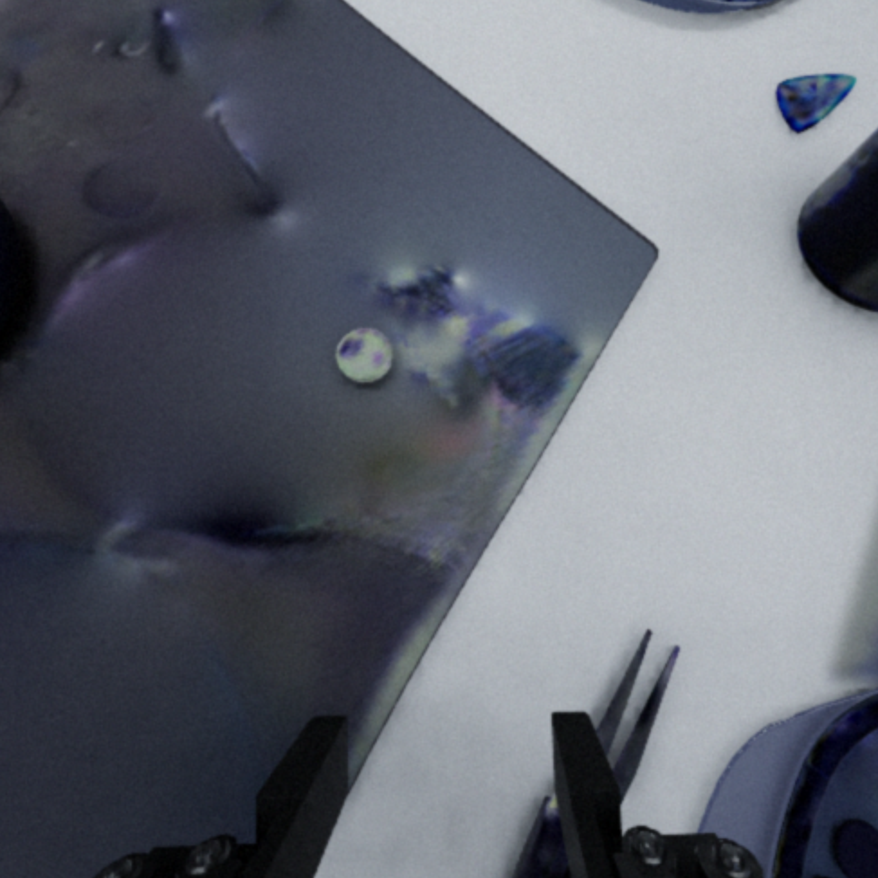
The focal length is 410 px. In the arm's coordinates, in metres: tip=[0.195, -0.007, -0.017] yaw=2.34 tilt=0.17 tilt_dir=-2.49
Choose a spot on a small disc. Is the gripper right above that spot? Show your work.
Small disc: at (372, 354)
Spot straight below the gripper: (462, 664)
Error right in the image ≈ -0.036 m
Error up in the image ≈ 0.104 m
Image right, in the arm's axes = (cos(yaw), sin(yaw)) = (cos(2.34), sin(2.34)) = (-0.696, 0.718)
Image up, in the arm's axes = (-sin(yaw), cos(yaw)) = (-0.718, -0.696)
Move = error right × image right + error up × image up = -0.036 × (-0.696, 0.718) + 0.104 × (-0.718, -0.696) = (-0.050, -0.098) m
Goal = tip + move = (0.195, -0.007) + (-0.050, -0.098) = (0.145, -0.105) m
Distance to move = √((-0.050)² + (-0.098)²) = 0.110 m
Lined up (within 0.02 m)? 0.110 ≥ 0.02, so no
